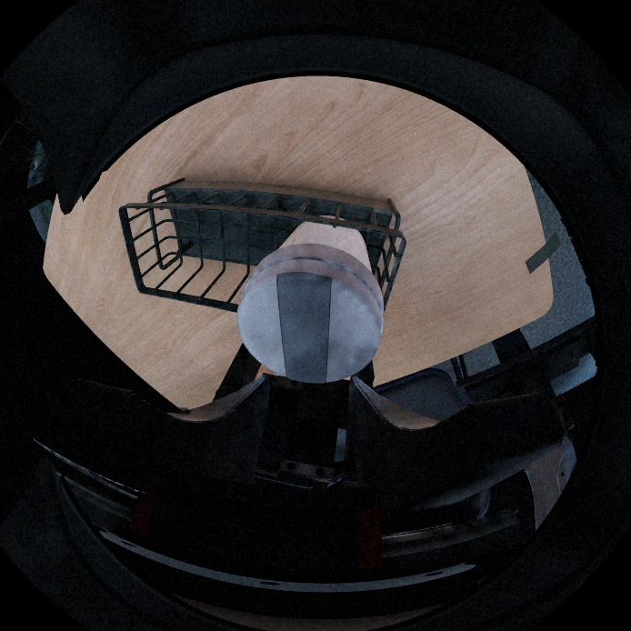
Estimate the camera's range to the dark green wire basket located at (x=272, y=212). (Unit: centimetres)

16.5 centimetres.

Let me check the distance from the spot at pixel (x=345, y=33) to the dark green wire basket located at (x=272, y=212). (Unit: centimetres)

16.3 centimetres.

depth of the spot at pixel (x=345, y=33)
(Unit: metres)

0.012 metres.

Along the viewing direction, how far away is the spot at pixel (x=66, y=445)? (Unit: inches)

1.0 inches.

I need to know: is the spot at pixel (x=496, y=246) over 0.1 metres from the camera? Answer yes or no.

Yes.

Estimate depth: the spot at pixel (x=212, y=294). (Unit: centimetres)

34.5 centimetres.

